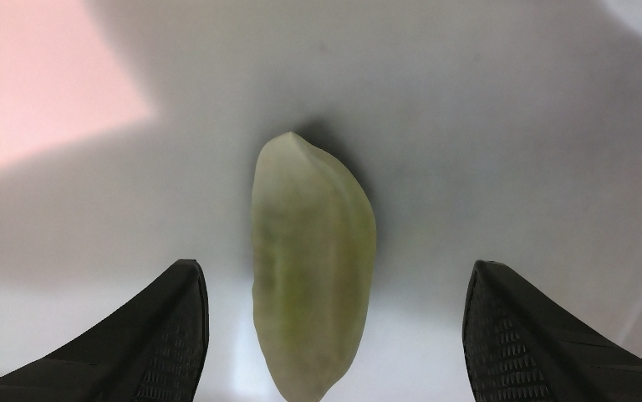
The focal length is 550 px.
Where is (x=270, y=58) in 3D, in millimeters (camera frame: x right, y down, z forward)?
(-12, -33, 128)

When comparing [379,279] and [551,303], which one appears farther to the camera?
[379,279]

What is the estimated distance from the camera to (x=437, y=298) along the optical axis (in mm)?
157

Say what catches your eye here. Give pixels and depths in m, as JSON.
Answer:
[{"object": "green dumpling", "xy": [314, 341], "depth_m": 0.123}]

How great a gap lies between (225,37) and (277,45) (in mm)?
12

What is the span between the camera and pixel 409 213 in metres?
0.145

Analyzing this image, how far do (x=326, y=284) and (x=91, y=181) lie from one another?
2.55 inches

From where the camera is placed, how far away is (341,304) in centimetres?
12.0

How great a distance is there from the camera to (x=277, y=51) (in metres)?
0.127

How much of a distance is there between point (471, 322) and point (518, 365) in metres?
0.025

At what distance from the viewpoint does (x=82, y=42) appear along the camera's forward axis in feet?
0.408

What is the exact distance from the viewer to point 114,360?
0.077 metres

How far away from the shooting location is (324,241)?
0.398ft

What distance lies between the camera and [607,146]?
0.139 m

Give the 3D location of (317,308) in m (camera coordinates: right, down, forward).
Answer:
(-0.001, 0.024, 0.121)

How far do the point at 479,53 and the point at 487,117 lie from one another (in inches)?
0.64

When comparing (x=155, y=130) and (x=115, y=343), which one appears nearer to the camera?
(x=115, y=343)
